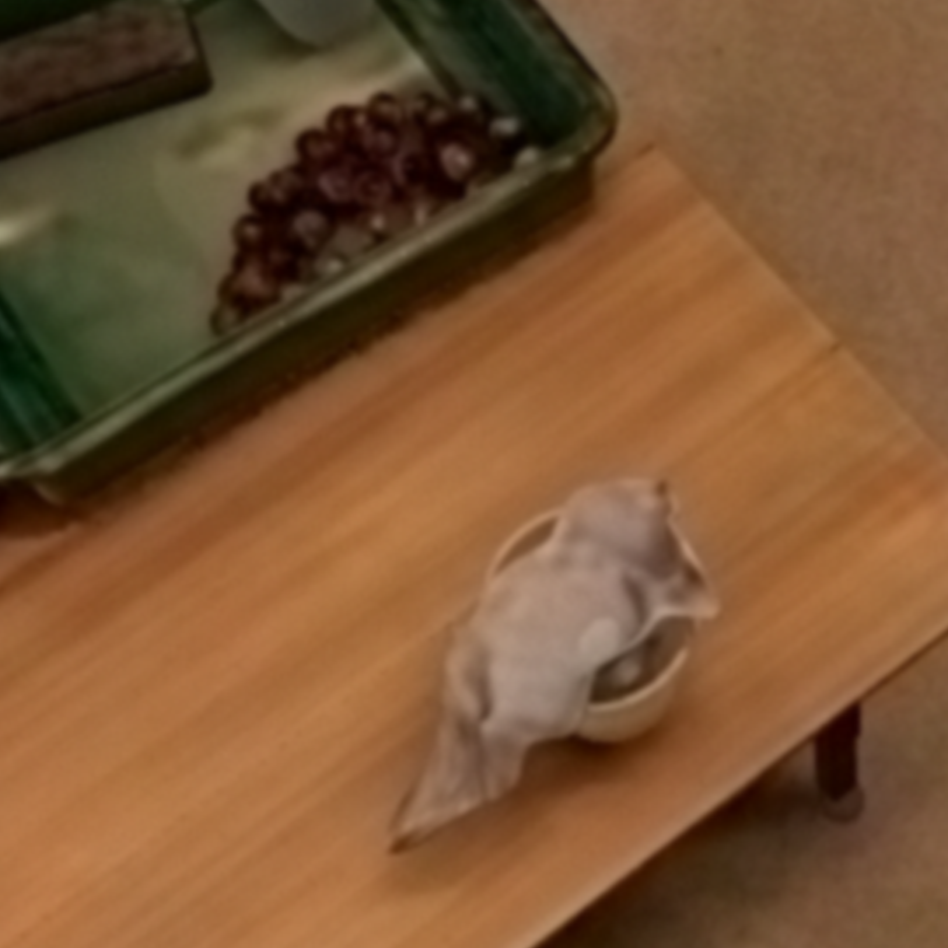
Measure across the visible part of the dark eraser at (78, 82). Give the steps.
Real size ≈ 5.5 cm
Edge pixels: (59, 25), (94, 128)
Size in pixels = √((94 − 59)² + (128 − 25)²) = 109 px
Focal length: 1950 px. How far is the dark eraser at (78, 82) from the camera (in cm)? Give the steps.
Distance = focal length × real size / size in pixels = 1950 × 5.5 / 109 = 98.4 cm
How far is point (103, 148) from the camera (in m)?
1.018
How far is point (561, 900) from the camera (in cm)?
87.5
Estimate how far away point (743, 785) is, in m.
0.890
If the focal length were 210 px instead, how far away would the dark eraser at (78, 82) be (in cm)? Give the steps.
Distance = focal length × real size / size in pixels = 210 × 5.5 / 109 = 10.6 cm
